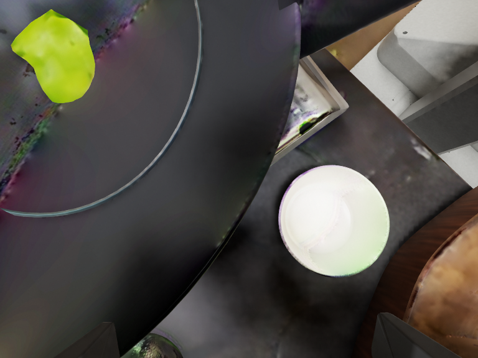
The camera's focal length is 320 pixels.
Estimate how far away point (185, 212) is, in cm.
16.5
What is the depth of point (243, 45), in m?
0.183
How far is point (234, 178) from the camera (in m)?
0.147
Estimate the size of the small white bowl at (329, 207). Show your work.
True size: about 11.1 cm
Edges: (293, 180), (374, 262)
Size in the image = sqrt((374 - 293)^2 + (262 - 180)^2) = 115 px
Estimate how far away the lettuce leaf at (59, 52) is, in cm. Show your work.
True size: about 7.0 cm
Edges: (34, 19), (87, 89)
Size in the image = sqrt((87 - 34)^2 + (89 - 19)^2) = 88 px
Depth = focal length * true size / size in the image = 320 * 7.0 / 88 = 25.5 cm
